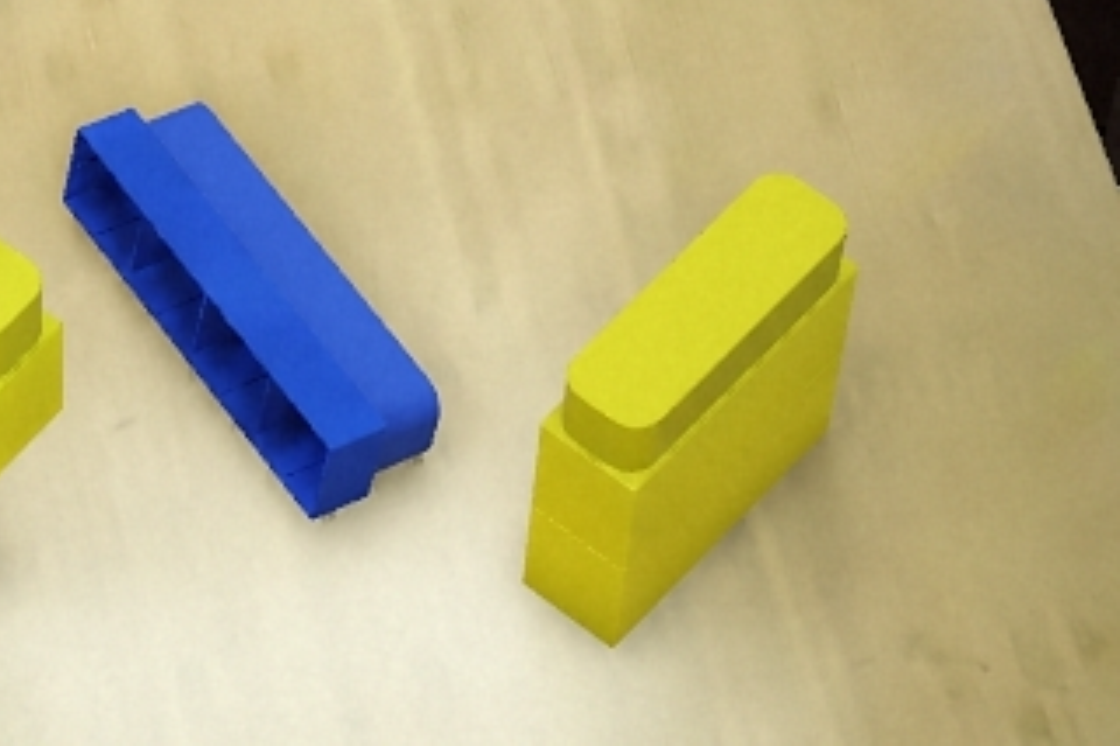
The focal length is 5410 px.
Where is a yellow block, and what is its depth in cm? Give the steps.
Location: (712, 358)
Edge pixels: (546, 516), (845, 217)
Apparent span = √((845 - 546)² + (516 - 217)²) = 423 px
Real span ≈ 10.9 cm
Depth = focal length · real span / apparent span = 5410 · 10.9 / 423 = 139.4 cm
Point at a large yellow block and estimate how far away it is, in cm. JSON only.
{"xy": [722, 502], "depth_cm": 143.4}
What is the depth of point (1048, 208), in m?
1.520
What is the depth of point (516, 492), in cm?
146.2
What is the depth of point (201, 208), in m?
1.484
